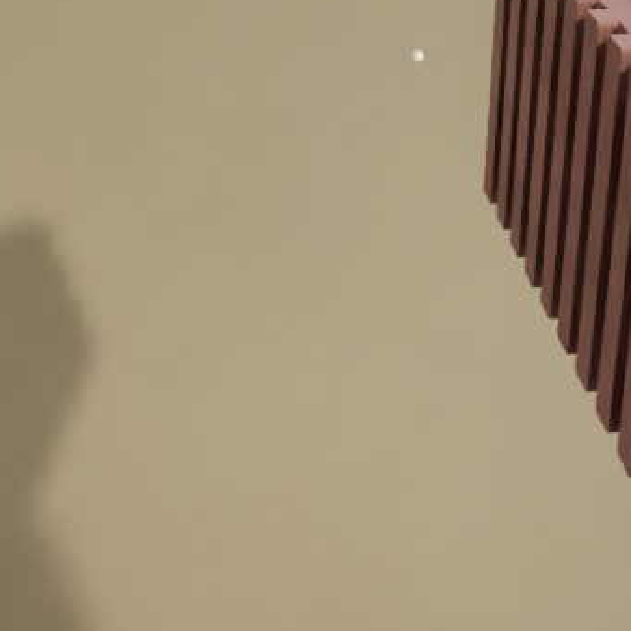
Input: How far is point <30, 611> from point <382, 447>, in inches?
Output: Estimated: 1.8 in.
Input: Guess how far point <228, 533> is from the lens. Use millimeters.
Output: 185 mm.
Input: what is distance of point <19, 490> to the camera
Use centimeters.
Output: 18.0 cm from the camera.
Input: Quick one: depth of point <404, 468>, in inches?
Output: It's about 7.5 in away.
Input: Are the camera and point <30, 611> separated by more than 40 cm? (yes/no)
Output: No.
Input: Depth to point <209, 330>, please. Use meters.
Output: That's 0.189 m.
